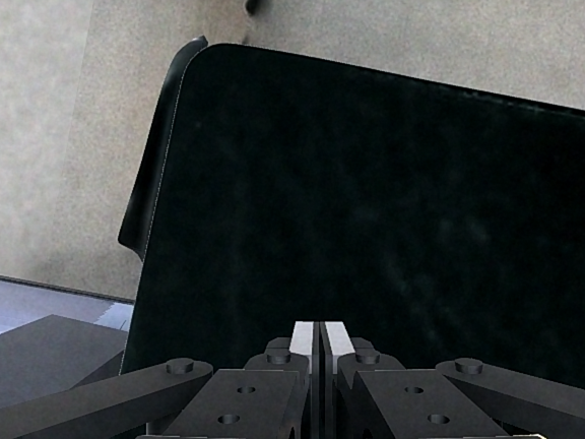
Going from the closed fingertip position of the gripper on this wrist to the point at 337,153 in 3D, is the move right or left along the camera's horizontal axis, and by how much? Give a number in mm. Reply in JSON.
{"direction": "right", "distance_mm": 28}

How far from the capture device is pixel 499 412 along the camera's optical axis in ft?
0.236

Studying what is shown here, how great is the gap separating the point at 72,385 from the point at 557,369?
0.462 m

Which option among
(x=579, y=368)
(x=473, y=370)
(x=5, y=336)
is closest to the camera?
(x=473, y=370)

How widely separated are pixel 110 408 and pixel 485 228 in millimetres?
334

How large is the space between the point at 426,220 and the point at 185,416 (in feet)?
1.056

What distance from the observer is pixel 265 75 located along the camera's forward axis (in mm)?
355

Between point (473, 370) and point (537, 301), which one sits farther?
point (537, 301)

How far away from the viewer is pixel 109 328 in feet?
2.266

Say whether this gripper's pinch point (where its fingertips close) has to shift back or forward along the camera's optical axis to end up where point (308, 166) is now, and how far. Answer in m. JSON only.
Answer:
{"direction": "forward", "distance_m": 0.227}

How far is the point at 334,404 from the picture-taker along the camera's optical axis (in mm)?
92

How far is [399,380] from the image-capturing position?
64mm

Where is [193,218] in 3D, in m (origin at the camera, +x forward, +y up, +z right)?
(0.357, 0.000, -0.076)

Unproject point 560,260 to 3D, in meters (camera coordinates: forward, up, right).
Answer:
(0.349, -0.032, 0.209)

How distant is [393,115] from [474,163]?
7.3cm

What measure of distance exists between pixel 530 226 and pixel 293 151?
19.4cm

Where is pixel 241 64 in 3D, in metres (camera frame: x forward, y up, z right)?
(0.356, 0.120, -0.039)

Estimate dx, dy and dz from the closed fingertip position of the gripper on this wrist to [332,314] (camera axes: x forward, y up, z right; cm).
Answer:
(22.7, -3.4, 2.4)

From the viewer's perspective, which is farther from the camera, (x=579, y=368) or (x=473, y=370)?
(x=579, y=368)

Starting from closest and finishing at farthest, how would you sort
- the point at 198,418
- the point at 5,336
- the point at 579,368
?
1. the point at 198,418
2. the point at 579,368
3. the point at 5,336

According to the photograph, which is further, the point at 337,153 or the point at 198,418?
the point at 337,153

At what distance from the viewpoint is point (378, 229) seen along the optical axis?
0.353 meters

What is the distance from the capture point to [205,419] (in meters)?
0.052

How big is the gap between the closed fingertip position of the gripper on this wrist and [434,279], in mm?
247

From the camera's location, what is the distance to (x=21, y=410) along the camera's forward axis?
0.068 meters

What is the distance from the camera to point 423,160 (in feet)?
1.155

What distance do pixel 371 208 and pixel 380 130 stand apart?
61 millimetres
